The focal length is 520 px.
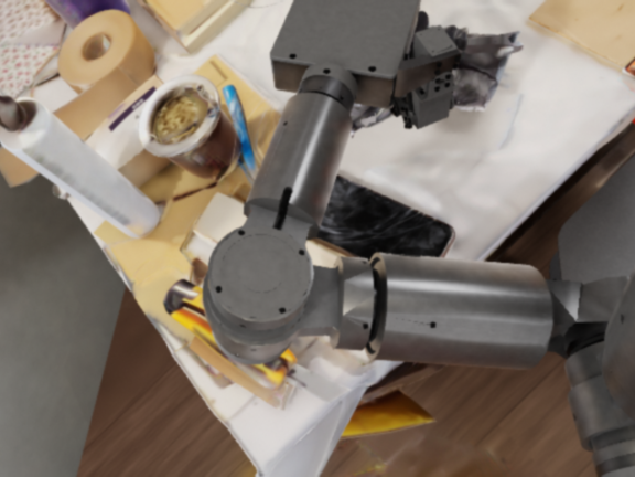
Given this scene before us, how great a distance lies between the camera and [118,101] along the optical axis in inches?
27.87

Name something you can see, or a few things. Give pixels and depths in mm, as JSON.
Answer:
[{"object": "white cylinder", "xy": [35, 144], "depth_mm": 452}, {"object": "blue pen", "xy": [227, 91], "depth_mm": 657}, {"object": "brown mate cup", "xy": [192, 115], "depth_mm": 563}]

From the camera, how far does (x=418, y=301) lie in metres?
0.326

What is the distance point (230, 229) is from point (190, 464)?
3.955ft

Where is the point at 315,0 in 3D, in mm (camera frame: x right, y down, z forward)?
(-2, -186, 410)

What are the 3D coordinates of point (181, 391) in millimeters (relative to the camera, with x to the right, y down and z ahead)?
(-424, 474, 1612)

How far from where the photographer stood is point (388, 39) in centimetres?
38.5

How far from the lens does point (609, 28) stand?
0.546 meters

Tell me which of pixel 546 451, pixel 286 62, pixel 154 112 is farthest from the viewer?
pixel 546 451

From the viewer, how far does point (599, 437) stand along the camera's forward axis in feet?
1.082

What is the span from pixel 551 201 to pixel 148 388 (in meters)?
1.284

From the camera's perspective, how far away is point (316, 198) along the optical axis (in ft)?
1.064

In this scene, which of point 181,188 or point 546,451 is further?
point 546,451

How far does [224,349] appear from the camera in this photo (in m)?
0.377

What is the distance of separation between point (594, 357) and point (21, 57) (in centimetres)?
89.1

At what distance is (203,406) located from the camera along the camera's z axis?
1572mm

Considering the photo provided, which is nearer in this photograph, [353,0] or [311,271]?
[311,271]

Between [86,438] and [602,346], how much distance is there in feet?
5.568
